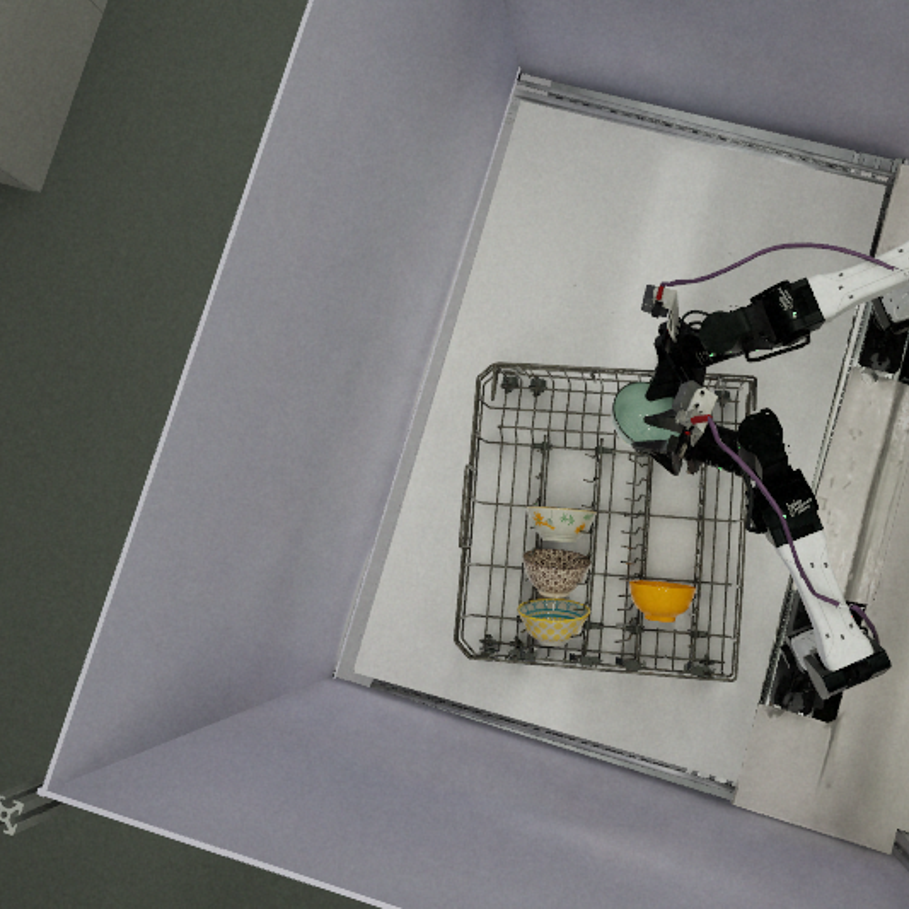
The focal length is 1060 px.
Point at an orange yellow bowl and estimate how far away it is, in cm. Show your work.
Pixel: (654, 604)
Edges: (633, 599), (690, 604)
Size in pixels = sqrt((690 - 633)**2 + (604 - 599)**2) = 57 px
True size ~ 9.5 cm
Distance from the camera = focal length * true size / size in pixels = 1060 * 9.5 / 57 = 176.7 cm
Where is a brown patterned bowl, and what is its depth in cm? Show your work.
Pixel: (539, 568)
Edges: (526, 573), (586, 573)
Size in pixels = 586 - 526 = 60 px
True size ~ 9.9 cm
Distance from the camera = focal length * true size / size in pixels = 1060 * 9.9 / 60 = 174.9 cm
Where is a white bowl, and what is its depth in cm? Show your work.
Pixel: (572, 522)
Edges: (532, 522), (587, 526)
Size in pixels = sqrt((587 - 532)**2 + (526 - 522)**2) = 55 px
True size ~ 9.4 cm
Distance from the camera = focal length * true size / size in pixels = 1060 * 9.4 / 55 = 181.2 cm
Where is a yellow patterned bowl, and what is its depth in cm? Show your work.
Pixel: (546, 628)
Edges: (523, 622), (583, 622)
Size in pixels = 583 - 523 = 60 px
True size ~ 9.9 cm
Distance from the camera = focal length * true size / size in pixels = 1060 * 9.9 / 60 = 174.9 cm
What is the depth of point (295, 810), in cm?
114.2
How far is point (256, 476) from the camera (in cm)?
129.5
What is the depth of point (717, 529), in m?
1.890
